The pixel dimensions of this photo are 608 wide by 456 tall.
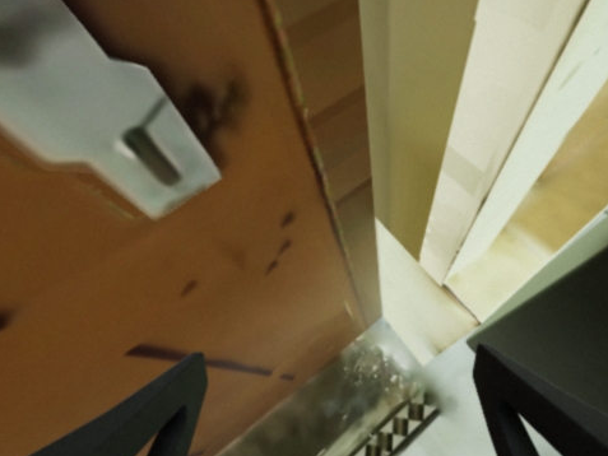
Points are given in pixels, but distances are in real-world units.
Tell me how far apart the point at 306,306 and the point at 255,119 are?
0.375 metres

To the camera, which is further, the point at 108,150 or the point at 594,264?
the point at 594,264

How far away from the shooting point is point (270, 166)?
25.2 cm

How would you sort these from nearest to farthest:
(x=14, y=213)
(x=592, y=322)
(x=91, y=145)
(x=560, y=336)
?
1. (x=91, y=145)
2. (x=14, y=213)
3. (x=592, y=322)
4. (x=560, y=336)

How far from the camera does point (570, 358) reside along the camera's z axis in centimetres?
48.8

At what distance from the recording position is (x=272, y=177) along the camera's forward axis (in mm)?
262

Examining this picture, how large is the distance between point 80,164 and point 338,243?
311 mm

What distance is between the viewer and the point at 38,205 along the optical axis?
0.183 meters

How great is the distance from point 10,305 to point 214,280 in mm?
138

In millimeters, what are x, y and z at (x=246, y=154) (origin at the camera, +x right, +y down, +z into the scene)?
(-38, -52, 230)

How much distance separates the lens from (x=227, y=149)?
0.219 metres

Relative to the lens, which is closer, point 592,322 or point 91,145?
point 91,145

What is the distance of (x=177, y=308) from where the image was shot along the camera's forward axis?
326 mm

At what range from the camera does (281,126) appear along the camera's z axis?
0.748ft

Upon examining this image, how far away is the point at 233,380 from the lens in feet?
1.922

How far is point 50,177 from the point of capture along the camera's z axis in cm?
17.6

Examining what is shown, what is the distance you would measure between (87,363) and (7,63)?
26.8 cm

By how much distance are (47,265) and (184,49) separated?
15.1cm

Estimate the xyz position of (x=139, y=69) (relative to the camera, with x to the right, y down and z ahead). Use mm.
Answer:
(-66, -65, 139)

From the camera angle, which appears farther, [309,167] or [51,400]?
[51,400]

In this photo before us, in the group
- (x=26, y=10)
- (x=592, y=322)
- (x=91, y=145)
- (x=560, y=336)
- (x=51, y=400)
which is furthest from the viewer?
(x=560, y=336)

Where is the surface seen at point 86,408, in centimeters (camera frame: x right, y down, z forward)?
(-21.1, 17.7, 36.6)

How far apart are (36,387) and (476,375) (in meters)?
0.335
